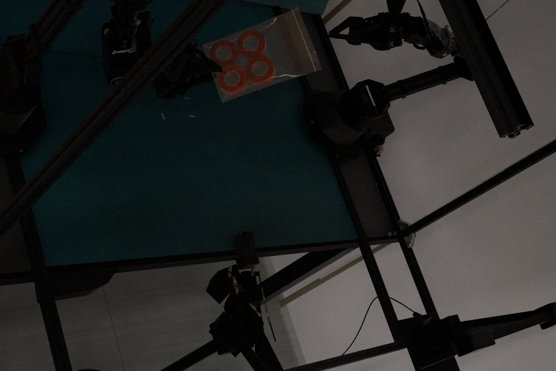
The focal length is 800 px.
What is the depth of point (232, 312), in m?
1.734
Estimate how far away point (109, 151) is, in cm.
165.1
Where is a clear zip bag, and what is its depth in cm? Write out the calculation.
Location: (248, 65)
Opposite edges: (221, 68), (309, 38)
Size in the image = sqrt((309 - 221)^2 + (68 - 38)^2) = 93 px
Actual size: about 19.2 cm
Distance = focal length * actual size / size in the image = 800 * 19.2 / 93 = 165.2 cm
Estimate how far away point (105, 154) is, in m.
1.640
